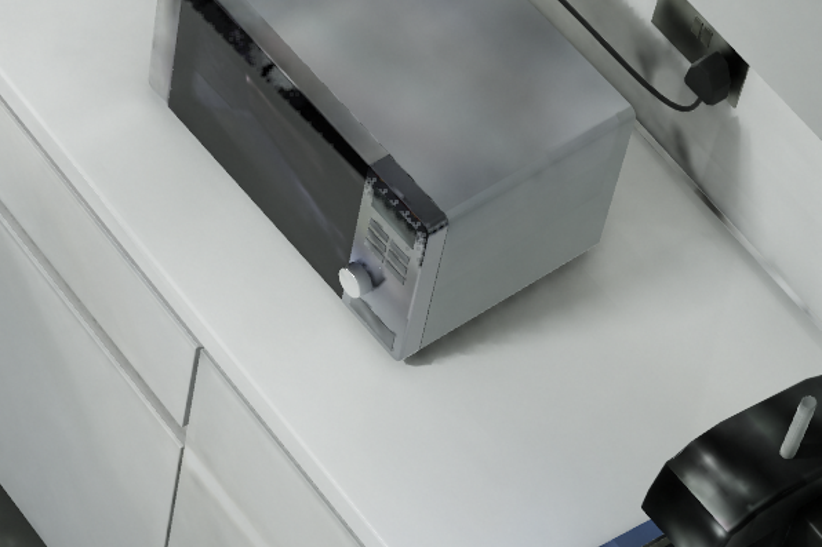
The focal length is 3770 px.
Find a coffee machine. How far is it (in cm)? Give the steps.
Location: (722, 493)
Edges: (691, 441), (799, 506)
Size in pixels = sqrt((799 - 691)^2 + (506 - 441)^2) = 126 px
Real size ≈ 12.5 cm
Depth = focal length * real size / size in pixels = 3770 * 12.5 / 126 = 374.0 cm
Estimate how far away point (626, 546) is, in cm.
390.1
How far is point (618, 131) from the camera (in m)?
3.932
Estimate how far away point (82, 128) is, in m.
4.180
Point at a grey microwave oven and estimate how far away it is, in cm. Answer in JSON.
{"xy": [486, 148], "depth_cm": 388.3}
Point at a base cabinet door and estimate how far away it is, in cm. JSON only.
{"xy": [84, 460], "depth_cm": 451.9}
